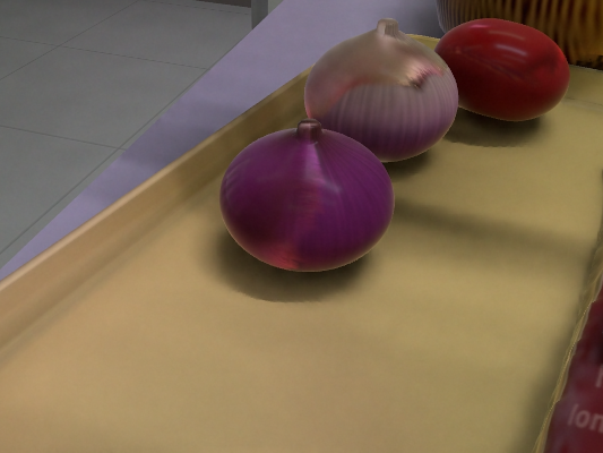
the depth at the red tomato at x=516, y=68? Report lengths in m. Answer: About 0.329 metres.
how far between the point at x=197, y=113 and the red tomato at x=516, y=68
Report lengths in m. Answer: About 0.178 metres.
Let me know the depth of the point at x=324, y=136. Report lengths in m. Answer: About 0.246 metres.
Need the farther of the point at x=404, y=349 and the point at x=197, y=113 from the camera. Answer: The point at x=197, y=113.
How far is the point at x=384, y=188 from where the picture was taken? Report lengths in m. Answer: About 0.249 metres.
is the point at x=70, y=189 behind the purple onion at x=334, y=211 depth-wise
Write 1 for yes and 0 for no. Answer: 1
